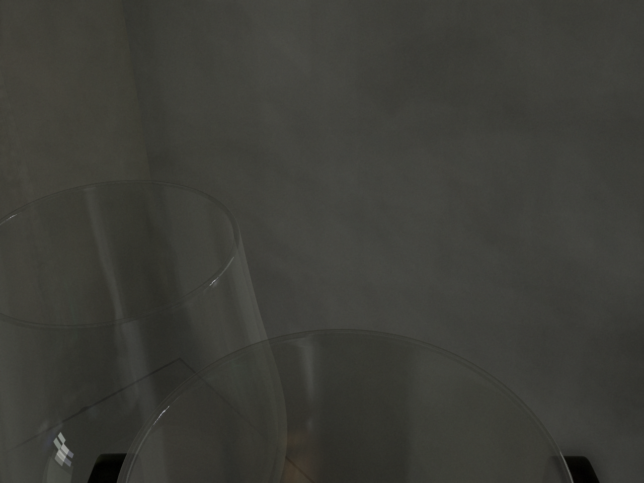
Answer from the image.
Relative to the camera, the spot at (346, 87) sits at a depth of 15.8 cm.
From where the picture was taken, the spot at (275, 97) is about 18.0 cm away.
The difference in camera distance, the spot at (321, 158) minus the spot at (594, 47), is 6.5 cm.
